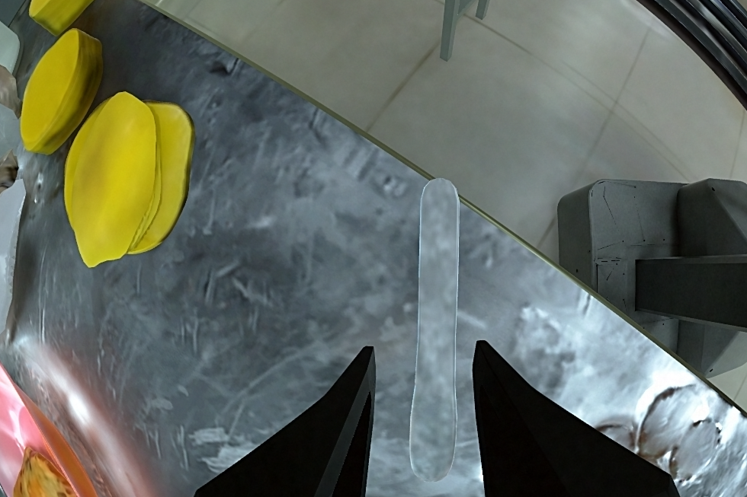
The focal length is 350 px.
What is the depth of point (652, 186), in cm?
72.3
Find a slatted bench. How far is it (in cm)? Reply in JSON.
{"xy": [687, 4], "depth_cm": 40.1}
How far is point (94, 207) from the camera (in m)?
0.125
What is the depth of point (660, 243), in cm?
70.7
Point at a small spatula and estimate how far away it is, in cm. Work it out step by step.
Pixel: (441, 445)
Edges: (417, 329), (455, 330)
Span in the image = √((455 - 417)² + (330 - 329)²) = 38 px
Real span ≈ 1.5 cm
Depth = focal length × real span / span in the image = 350 × 1.5 / 38 = 13.8 cm
